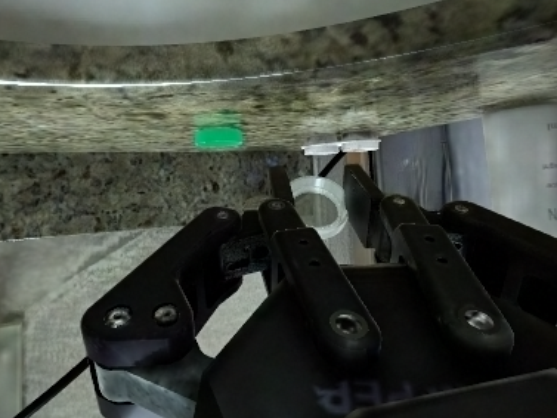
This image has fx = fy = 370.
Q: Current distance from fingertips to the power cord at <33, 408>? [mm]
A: 239 mm
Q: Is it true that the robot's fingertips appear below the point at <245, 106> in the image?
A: yes
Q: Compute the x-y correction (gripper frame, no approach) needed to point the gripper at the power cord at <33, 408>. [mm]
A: left 171 mm / down 166 mm
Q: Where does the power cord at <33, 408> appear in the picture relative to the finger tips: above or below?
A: below
